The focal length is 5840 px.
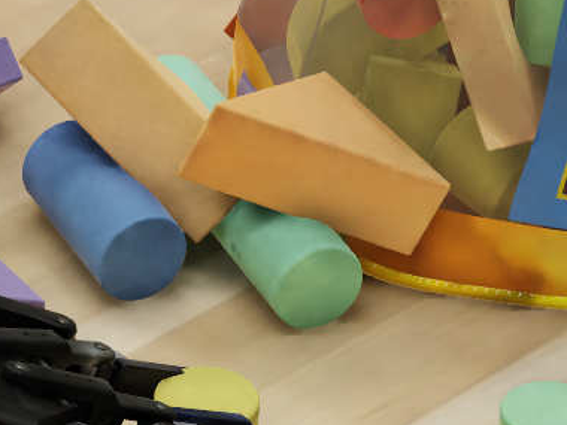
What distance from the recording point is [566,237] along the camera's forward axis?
230.5 cm

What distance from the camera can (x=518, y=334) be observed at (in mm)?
2310

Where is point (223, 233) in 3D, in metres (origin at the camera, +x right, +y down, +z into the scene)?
(-0.024, 0.008, 2.326)

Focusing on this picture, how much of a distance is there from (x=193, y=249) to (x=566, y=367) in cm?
16.4

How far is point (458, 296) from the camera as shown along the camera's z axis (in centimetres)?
232.8

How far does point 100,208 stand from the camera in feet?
7.569

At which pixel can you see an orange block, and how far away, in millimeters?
[249, 139], 2280 millimeters

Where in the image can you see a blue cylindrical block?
[54,176]

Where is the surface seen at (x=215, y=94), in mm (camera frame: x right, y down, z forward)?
(-28, -48, 2378)

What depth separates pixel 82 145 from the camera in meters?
2.337

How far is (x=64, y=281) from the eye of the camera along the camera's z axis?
2.325 m

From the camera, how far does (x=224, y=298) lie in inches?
91.36

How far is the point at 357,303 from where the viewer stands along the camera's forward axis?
2.322 meters

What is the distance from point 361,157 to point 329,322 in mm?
70
